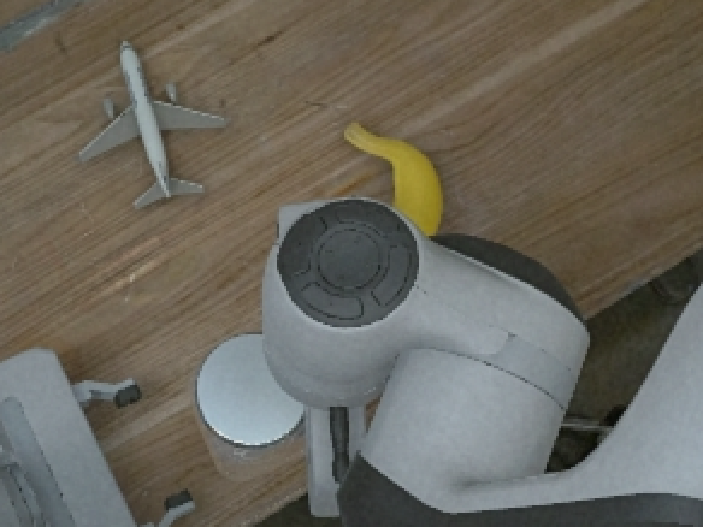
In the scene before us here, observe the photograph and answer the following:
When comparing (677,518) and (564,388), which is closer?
(677,518)

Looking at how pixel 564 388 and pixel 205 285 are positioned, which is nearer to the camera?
pixel 564 388

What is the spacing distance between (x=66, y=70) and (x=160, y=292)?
215 millimetres

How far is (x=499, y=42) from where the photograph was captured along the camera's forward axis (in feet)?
3.895

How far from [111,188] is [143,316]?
4.51 inches

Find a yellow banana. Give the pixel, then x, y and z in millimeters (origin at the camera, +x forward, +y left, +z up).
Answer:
(422, 186), at (1104, -59, 63)

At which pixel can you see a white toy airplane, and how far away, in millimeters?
(116,133), 1128 millimeters

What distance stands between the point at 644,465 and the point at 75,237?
0.679 metres

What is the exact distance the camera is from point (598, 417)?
6.516ft

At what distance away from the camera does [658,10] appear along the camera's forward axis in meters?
1.206

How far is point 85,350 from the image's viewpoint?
3.550 feet

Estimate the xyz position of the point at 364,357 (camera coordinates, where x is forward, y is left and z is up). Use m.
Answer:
(0.685, -0.007, -0.048)

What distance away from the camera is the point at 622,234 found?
1141mm

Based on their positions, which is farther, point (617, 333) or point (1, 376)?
point (617, 333)

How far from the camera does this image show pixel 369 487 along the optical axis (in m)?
0.672

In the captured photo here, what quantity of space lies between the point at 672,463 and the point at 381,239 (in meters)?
0.199

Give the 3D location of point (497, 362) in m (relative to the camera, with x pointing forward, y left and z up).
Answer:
(0.680, -0.075, -0.051)

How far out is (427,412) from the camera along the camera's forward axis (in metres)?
0.676

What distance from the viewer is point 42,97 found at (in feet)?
3.754
